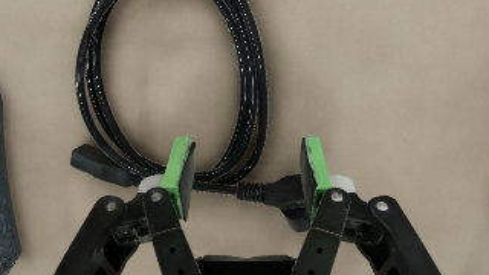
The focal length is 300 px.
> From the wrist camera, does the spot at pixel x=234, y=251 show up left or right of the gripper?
left
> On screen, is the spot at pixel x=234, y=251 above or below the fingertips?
below
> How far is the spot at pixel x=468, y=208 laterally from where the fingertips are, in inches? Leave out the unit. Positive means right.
8.4
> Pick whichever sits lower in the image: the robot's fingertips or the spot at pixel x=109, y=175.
the spot at pixel x=109, y=175
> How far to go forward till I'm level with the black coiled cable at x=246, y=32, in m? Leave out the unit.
0.055
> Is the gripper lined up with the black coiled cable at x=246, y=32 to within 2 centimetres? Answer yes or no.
no
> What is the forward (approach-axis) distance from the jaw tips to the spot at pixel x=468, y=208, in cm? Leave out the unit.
1.8
